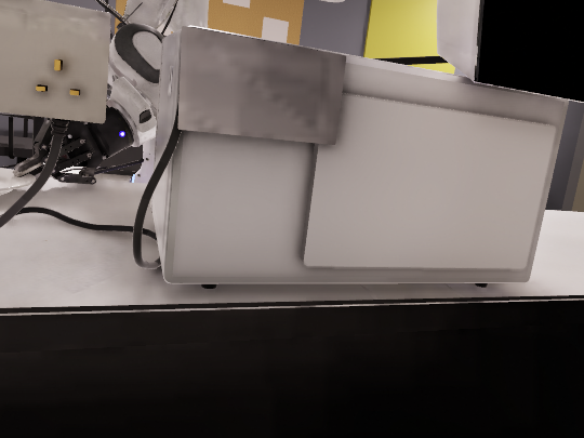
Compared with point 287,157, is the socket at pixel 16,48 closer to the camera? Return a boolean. True
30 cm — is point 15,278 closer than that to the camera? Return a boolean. False
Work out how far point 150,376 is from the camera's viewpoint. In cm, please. 54.5 cm.
